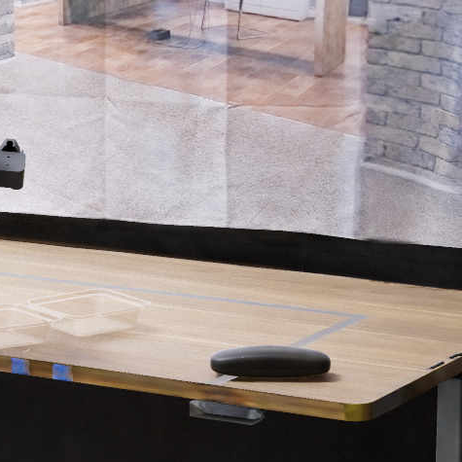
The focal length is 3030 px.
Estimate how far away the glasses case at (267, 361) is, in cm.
411.6
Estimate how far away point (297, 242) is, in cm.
482.8
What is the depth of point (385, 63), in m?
4.650
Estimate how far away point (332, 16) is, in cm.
467.8
